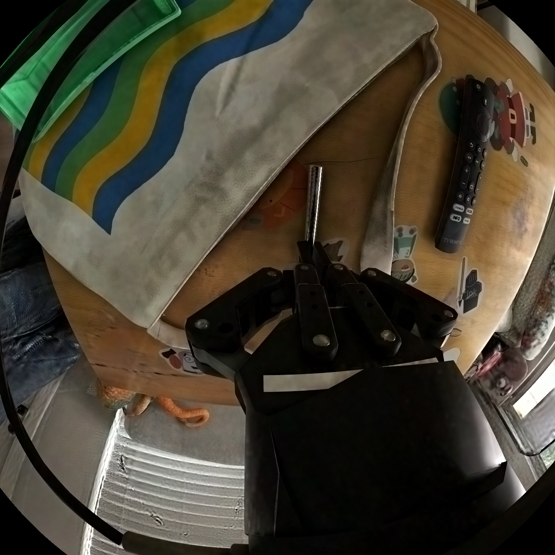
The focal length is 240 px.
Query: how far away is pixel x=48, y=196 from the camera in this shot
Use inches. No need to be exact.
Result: 5 in or so.
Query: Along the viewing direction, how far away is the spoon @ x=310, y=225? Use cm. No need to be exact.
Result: It's about 15 cm away.
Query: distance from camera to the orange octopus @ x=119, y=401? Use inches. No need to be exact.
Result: That's 28 in.
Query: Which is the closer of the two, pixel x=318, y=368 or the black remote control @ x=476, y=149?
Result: Pixel x=318, y=368 is closest.
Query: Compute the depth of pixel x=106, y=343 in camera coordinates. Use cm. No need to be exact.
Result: It's 23 cm away.
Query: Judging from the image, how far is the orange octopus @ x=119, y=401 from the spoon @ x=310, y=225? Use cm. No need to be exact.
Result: Close to 100 cm.
